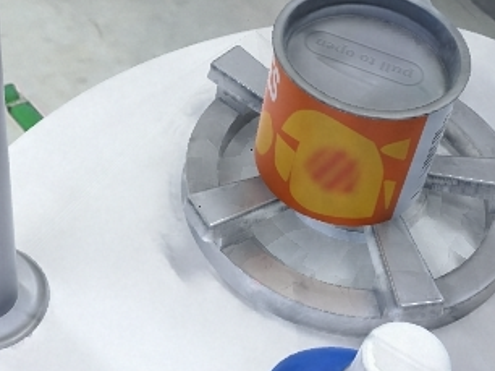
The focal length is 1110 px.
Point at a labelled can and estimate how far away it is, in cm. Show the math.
Location: (324, 151)
Edge pixels: (258, 127), (428, 171)
Span in the image = √((428 - 258)² + (171 - 127)²) = 176 px
True span ≈ 6.0 cm
Distance = focal length × true span / span in the image = 1110 × 6.0 / 176 = 37.8 cm
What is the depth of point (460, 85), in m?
0.358
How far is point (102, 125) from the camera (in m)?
0.446
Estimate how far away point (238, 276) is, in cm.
39.2
